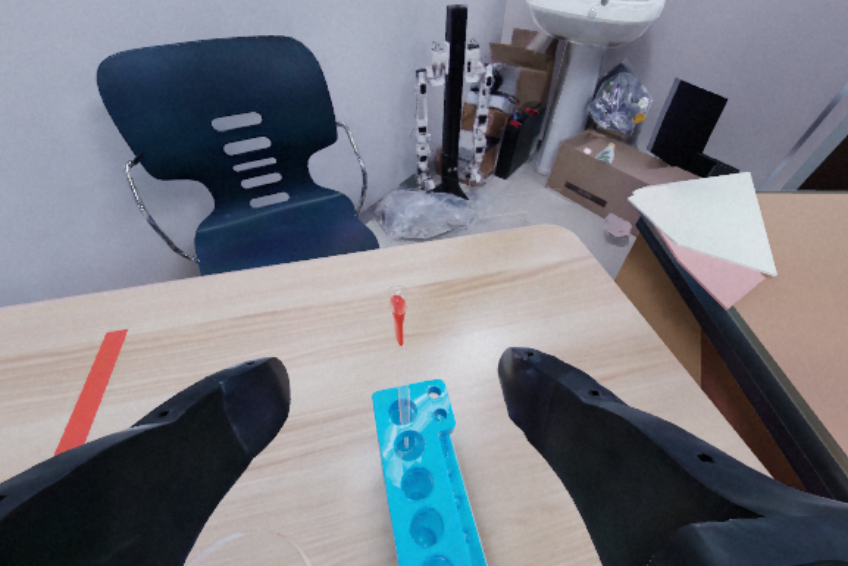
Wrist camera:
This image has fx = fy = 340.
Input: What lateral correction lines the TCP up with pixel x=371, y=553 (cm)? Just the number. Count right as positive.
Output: -2.9
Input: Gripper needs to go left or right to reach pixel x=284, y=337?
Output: left
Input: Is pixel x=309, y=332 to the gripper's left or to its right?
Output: left
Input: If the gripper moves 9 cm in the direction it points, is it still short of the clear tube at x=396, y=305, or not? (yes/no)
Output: No
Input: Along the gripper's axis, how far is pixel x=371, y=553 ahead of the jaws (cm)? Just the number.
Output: 1.8
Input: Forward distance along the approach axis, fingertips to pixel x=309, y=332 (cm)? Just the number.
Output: 19.7
